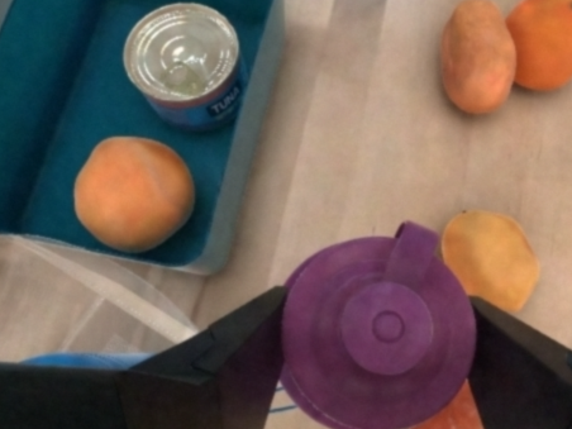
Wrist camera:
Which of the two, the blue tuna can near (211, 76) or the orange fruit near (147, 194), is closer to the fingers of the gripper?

the orange fruit

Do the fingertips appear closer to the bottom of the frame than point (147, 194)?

yes

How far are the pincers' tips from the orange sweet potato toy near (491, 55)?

about 25.8 cm

